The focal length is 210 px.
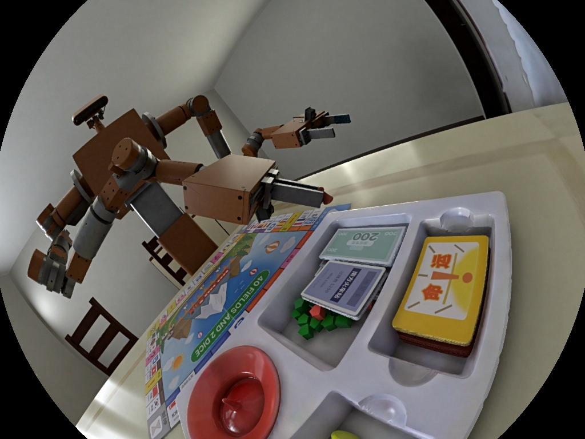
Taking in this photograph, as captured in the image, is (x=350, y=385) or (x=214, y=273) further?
(x=214, y=273)

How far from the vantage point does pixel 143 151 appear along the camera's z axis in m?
0.254

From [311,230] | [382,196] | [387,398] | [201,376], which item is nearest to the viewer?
[387,398]

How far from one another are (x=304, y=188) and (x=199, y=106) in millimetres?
649

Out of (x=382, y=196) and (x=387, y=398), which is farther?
(x=382, y=196)

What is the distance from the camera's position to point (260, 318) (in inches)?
6.64

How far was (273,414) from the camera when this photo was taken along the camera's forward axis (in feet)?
0.266

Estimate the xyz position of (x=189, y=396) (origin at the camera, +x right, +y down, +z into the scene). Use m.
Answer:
(-0.093, 0.159, 0.121)

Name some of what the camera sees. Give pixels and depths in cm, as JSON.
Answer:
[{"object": "red round plastic dish", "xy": [237, 399], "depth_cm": 11.1}, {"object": "dining chair", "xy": [83, 324], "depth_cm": 64.2}]

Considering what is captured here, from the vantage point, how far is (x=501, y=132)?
0.160 meters

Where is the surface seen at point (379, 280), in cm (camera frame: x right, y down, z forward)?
(6.0, 4.2, 13.1)

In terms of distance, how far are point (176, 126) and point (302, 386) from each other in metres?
0.837

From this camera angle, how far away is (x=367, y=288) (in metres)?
0.130

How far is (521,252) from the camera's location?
0.252 ft

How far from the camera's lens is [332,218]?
230 millimetres

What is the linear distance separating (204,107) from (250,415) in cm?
86.5

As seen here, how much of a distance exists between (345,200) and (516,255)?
0.826 ft

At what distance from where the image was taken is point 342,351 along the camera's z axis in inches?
4.85
